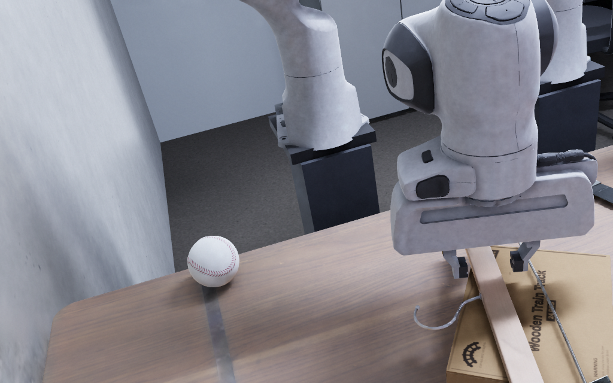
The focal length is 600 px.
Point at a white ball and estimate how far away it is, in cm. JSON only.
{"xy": [216, 264], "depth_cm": 80.8}
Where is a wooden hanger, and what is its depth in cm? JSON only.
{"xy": [513, 335], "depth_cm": 57.9}
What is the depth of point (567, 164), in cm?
57.7
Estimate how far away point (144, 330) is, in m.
0.800
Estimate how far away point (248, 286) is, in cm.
84.1
